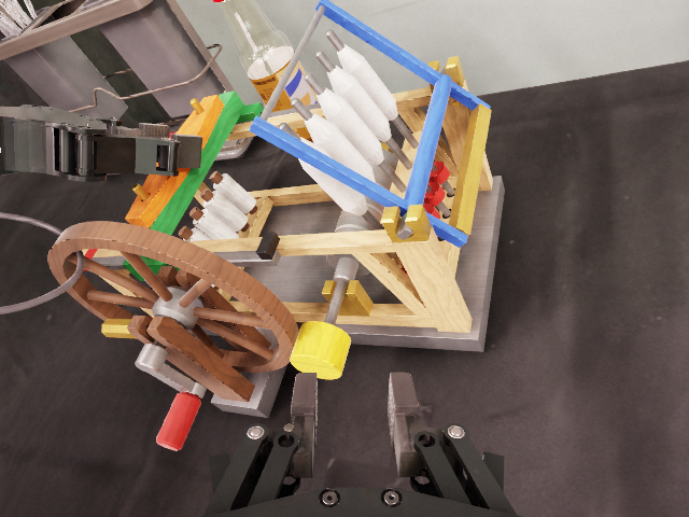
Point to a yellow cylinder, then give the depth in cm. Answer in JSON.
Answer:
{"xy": [312, 347], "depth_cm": 25.2}

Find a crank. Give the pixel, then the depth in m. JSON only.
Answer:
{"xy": [148, 358], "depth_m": 0.253}

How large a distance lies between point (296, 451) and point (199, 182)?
0.214 m

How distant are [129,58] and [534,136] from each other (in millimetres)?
360

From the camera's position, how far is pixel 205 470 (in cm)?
31.1

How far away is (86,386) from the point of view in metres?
0.405

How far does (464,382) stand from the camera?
0.279 metres

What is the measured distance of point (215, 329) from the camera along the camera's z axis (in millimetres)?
282

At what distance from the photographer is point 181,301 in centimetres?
26.2

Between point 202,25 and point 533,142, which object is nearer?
point 533,142

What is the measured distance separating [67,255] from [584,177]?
1.010ft

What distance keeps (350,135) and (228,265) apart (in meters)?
0.089

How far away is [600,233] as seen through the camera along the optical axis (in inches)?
11.86

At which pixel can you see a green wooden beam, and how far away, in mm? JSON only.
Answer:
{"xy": [235, 112], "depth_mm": 351}

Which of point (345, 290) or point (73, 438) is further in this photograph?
point (73, 438)

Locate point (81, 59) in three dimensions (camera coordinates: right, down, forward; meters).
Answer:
(-0.275, -0.208, 0.529)

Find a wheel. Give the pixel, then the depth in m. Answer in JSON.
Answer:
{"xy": [198, 261], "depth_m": 0.220}

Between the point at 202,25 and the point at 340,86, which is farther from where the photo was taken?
the point at 202,25

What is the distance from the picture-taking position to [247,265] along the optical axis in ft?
0.881

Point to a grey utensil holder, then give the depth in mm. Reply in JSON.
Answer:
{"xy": [29, 40], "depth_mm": 469}

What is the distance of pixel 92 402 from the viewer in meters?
0.391

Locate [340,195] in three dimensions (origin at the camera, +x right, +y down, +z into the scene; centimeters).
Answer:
(-0.2, -3.0, 23.7)
